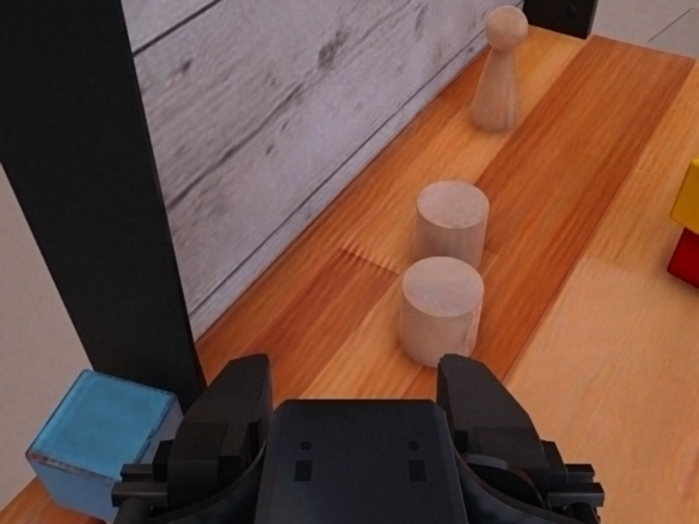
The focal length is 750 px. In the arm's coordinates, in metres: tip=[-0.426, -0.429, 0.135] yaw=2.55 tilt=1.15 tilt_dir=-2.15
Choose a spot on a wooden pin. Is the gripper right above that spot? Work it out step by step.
Wooden pin: pixel (506, 30)
Going straight down, the gripper lands at: (357, 500)
Gap right in the picture ≈ 0.069 m
Gap up in the picture ≈ 0.200 m
Picture right, in the arm's axes = (cos(yaw), sin(yaw)) = (cos(2.55), sin(2.55)) = (-0.830, 0.558)
Picture up, in the arm's axes = (-sin(yaw), cos(yaw)) = (-0.558, -0.830)
Move = gap right × picture right + gap up × picture up = 0.069 × (-0.830, 0.558) + 0.200 × (-0.558, -0.830) = (-0.169, -0.127) m
Target = tip + move = (-0.426, -0.429) + (-0.169, -0.127) = (-0.595, -0.556) m
Distance to move = √((-0.169)² + (-0.127)²) = 0.211 m
Lined up (within 0.02 m)? 0.211 ≥ 0.02, so no
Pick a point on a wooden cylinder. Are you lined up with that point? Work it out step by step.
Wooden cylinder: pixel (449, 301)
Going straight down, the gripper lands at: (357, 500)
Gap right in the picture ≈ 0.033 m
Gap up in the picture ≈ 0.059 m
Picture right, in the arm's axes = (cos(yaw), sin(yaw)) = (cos(2.55), sin(2.55)) = (-0.830, 0.558)
Picture up, in the arm's axes = (-sin(yaw), cos(yaw)) = (-0.558, -0.830)
Move = gap right × picture right + gap up × picture up = 0.033 × (-0.830, 0.558) + 0.059 × (-0.558, -0.830) = (-0.060, -0.031) m
Target = tip + move = (-0.426, -0.429) + (-0.060, -0.031) = (-0.486, -0.460) m
Distance to move = √((-0.060)² + (-0.031)²) = 0.068 m
Lined up (within 0.02 m)? 0.068 ≥ 0.02, so no
